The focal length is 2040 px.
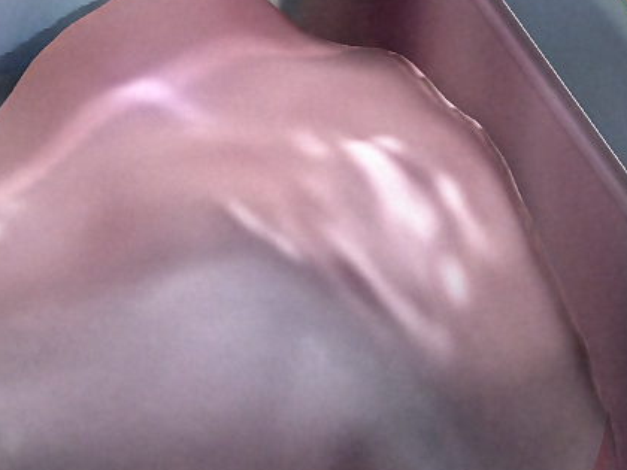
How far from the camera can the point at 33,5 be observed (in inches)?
18.87

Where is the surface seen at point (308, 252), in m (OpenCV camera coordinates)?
(-0.001, 0.004, 0.401)

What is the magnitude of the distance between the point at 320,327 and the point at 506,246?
50 millimetres

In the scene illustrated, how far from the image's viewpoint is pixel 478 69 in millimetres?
431

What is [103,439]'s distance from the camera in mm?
377

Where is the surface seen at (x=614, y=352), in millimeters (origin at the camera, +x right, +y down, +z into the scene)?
(60, 24, 406)

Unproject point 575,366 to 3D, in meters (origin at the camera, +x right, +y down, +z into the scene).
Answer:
(0.053, 0.026, 0.410)

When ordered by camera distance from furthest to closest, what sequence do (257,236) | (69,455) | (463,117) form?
(463,117), (257,236), (69,455)

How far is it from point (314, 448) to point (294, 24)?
12.2cm

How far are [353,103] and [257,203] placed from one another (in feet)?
0.140

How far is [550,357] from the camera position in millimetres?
409

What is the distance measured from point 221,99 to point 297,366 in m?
0.076

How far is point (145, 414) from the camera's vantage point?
37.9 cm

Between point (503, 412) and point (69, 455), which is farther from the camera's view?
point (503, 412)

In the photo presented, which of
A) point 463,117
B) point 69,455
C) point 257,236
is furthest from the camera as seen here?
point 463,117

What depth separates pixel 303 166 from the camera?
41.9cm

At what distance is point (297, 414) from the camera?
383 mm

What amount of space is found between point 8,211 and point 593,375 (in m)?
0.123

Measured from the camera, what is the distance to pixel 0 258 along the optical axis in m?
0.403

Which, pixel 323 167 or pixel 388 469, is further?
pixel 323 167

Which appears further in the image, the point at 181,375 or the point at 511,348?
the point at 511,348

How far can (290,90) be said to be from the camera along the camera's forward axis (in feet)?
1.440

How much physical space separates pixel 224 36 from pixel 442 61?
0.160 ft
